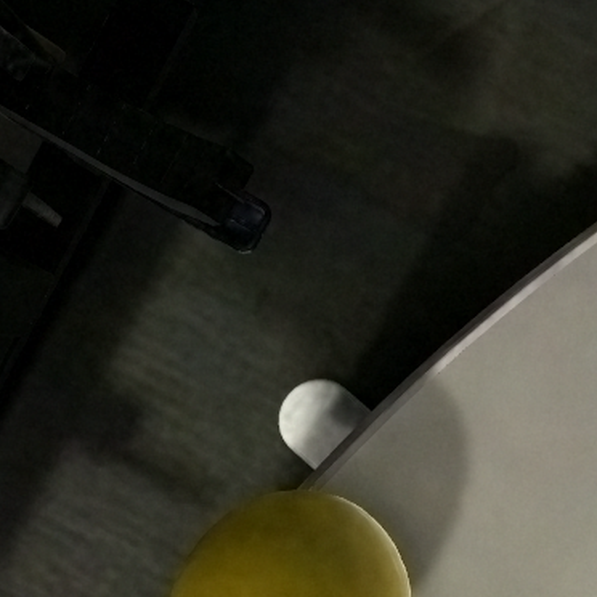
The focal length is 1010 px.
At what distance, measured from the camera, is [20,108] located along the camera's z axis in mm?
280

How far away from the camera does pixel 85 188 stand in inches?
34.94

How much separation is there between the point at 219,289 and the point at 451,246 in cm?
23.0

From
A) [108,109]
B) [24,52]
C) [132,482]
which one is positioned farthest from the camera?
[132,482]

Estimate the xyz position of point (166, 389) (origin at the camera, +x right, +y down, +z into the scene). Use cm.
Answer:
(-13.0, 8.9, 99.0)

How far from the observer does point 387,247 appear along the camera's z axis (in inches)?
39.28

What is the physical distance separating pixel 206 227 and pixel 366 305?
2.294ft

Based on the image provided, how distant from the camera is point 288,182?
0.999 meters

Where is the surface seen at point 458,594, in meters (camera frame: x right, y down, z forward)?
(0.041, 0.076, 0.253)

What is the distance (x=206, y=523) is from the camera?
3.234ft

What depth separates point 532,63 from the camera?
1.006 m

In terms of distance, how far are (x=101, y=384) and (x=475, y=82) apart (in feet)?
1.524

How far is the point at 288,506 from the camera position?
0.707 feet

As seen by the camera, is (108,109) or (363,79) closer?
(108,109)

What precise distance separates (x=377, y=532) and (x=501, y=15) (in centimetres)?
87.0

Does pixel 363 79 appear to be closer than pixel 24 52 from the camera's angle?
No

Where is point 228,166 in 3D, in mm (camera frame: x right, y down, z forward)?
(-17, -33, 260)

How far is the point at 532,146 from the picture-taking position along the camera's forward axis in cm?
100.3

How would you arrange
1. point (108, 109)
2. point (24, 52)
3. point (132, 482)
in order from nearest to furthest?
point (24, 52)
point (108, 109)
point (132, 482)

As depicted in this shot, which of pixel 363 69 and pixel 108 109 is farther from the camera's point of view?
pixel 363 69

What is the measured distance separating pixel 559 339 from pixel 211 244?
758 millimetres

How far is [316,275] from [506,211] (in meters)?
0.194

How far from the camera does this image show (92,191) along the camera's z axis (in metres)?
0.888
